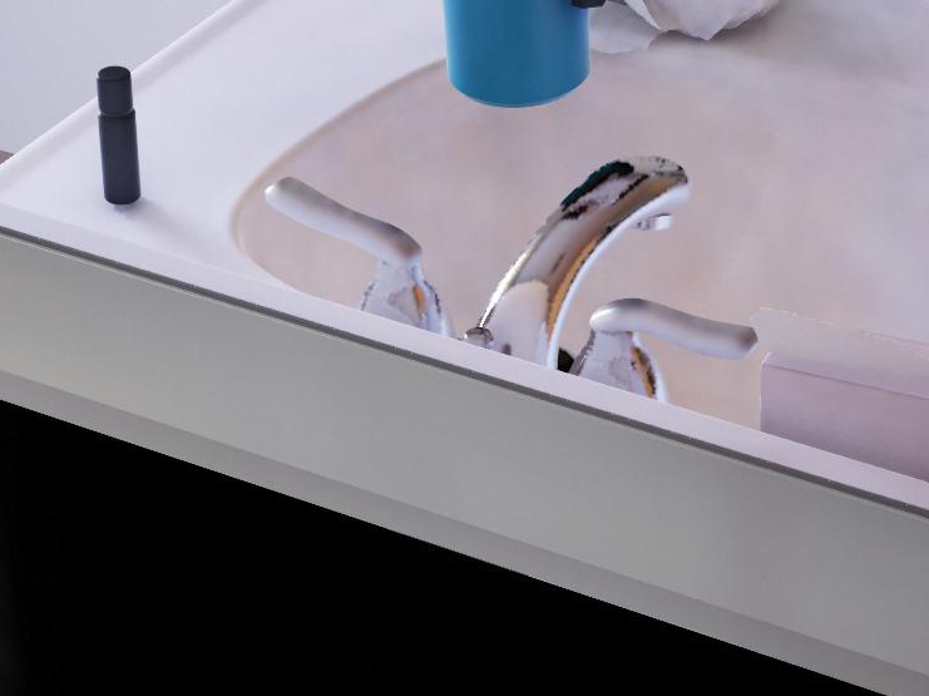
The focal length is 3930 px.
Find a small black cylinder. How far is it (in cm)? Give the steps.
Position in the image: (119, 105)
Opposite edges: (112, 65), (123, 205)
Apparent size = sqrt((123 - 112)^2 + (205 - 65)^2) = 140 px
Actual size ≈ 6.5 cm
Distance from the camera = focal length * actual size / apparent size = 3930 * 6.5 / 140 = 182.5 cm
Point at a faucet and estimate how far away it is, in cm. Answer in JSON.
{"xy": [548, 277], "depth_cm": 156.9}
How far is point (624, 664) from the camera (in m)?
1.56
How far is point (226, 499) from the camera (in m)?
1.65
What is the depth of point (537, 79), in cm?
173.9
